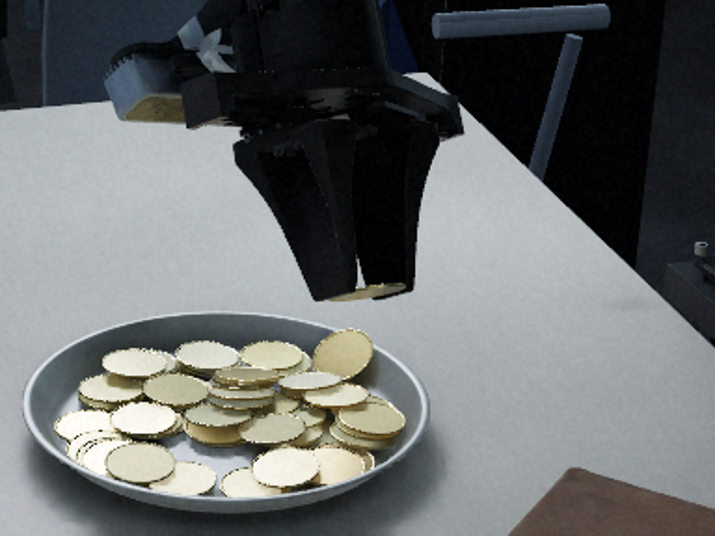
Relative to the camera, the gold coin located at column 397, row 287 sits at a depth of 81.9 centimeters.
Looking through the camera, the spot at pixel column 637, row 142 is about 260.3 centimeters away.
The straight-line distance between the spot at pixel column 544, row 300 and the gold coin located at column 397, row 287 is 32.0 centimeters.
Of the spot at pixel column 553, row 241 and the spot at pixel column 419, row 131, nearest the camera position is the spot at pixel column 419, row 131.
